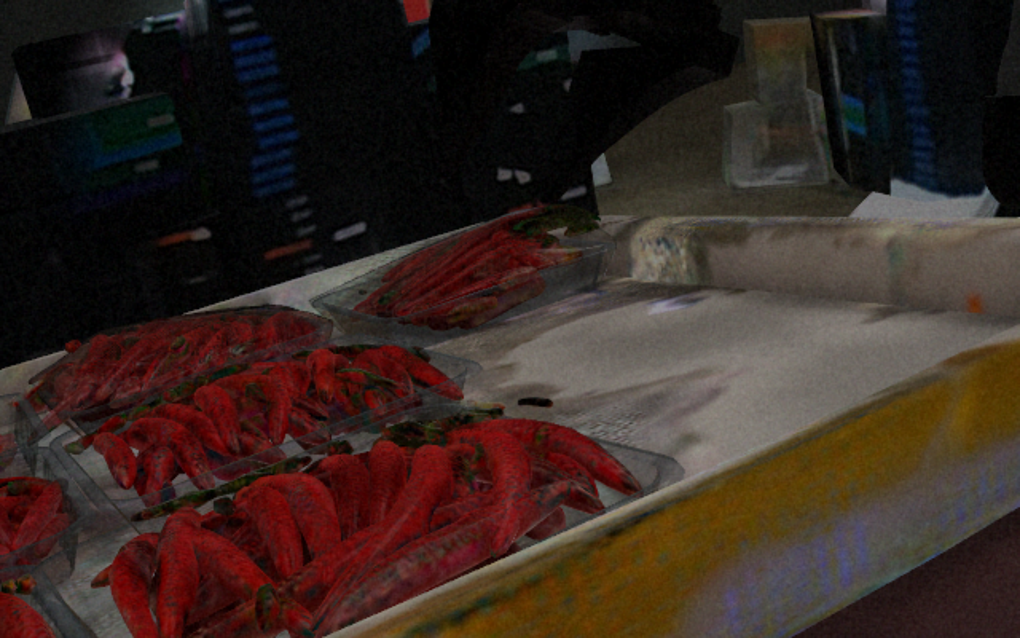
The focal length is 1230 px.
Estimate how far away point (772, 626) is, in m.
0.245
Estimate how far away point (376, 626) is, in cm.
21.1
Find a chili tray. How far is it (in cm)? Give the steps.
Pixel: (501, 251)
Edge pixels: (336, 327), (605, 232)
Apparent span = √((605 − 336)² + (327 − 232)²) = 285 px
True span ≈ 13.4 cm
Depth = focal length × true span ÷ apparent span = 1230 × 13.4 ÷ 285 = 57.8 cm
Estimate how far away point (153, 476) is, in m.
0.377
